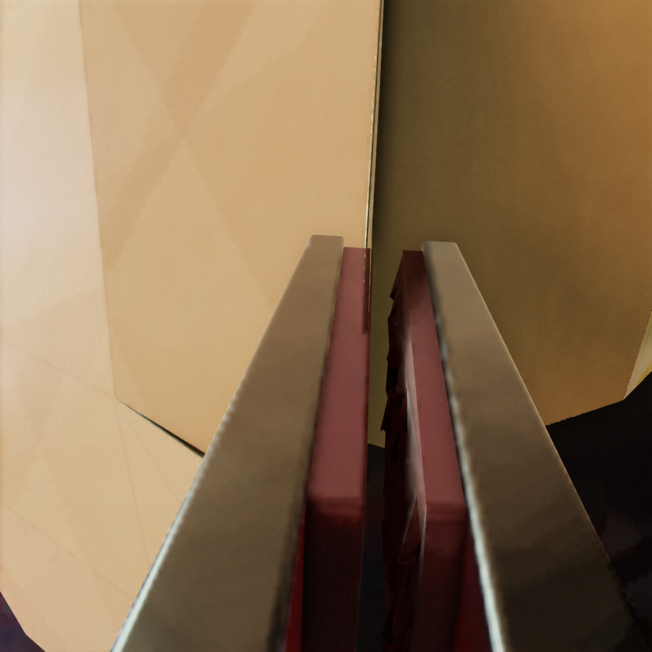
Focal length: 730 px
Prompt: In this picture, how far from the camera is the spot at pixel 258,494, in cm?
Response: 3.6 centimetres

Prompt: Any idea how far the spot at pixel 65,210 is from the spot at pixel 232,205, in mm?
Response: 55 millimetres

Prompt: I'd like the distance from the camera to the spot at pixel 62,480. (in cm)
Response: 22.2 centimetres

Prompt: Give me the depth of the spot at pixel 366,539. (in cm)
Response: 22.6 centimetres

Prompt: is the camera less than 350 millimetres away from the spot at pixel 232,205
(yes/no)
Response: Yes

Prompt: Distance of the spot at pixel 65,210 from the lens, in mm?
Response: 177 millimetres

